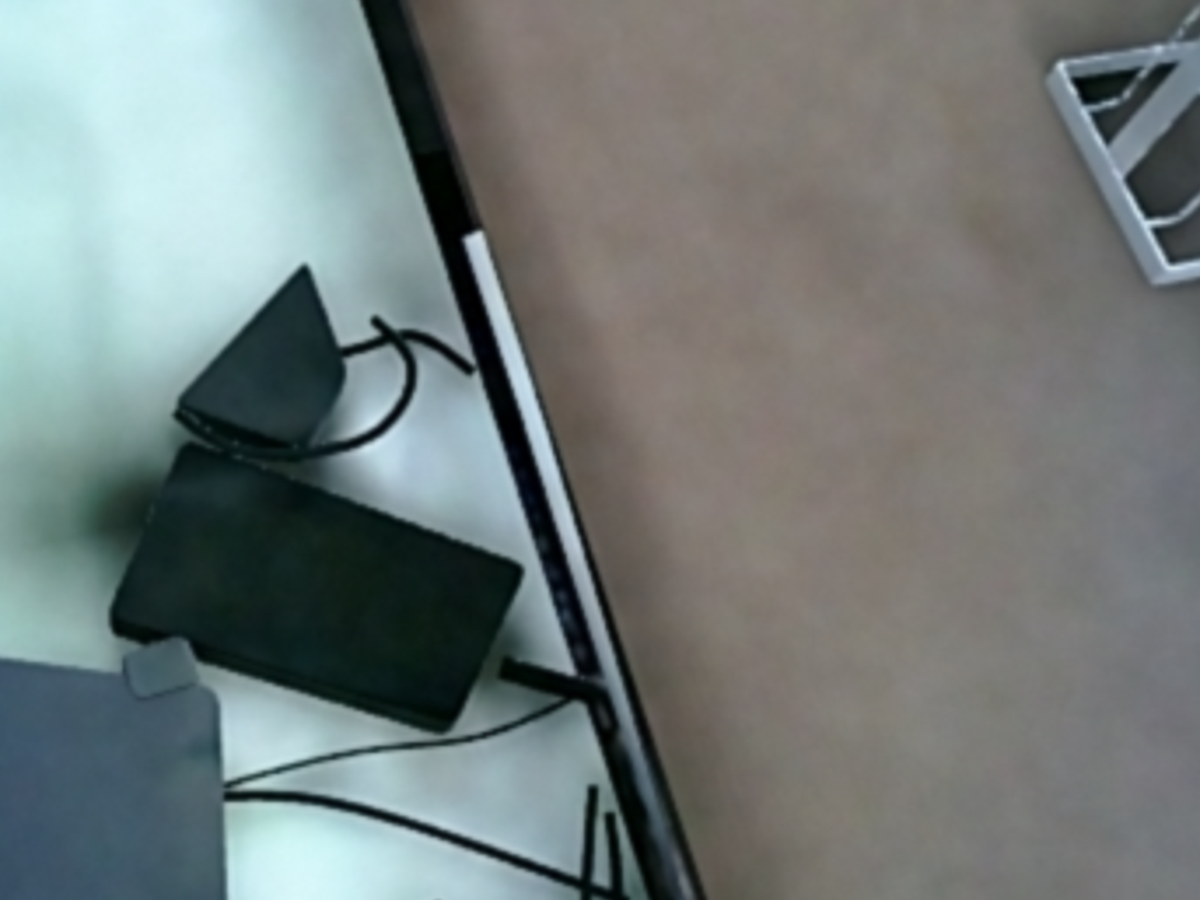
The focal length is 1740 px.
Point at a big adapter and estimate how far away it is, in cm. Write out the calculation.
Location: (386, 611)
Edge pixels: (140, 532), (485, 661)
Span in pixels = √((485 − 140)² + (661 − 532)²) = 368 px
Actual span ≈ 15.7 cm
Depth = focal length × actual span / span in pixels = 1740 × 15.7 / 368 = 74.2 cm
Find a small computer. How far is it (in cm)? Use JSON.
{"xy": [50, 831], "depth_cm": 68.2}
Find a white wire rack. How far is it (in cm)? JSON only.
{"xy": [1156, 120], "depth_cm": 89.0}
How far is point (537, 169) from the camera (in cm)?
89.8
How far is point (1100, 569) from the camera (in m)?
0.825
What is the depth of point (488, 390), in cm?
83.4
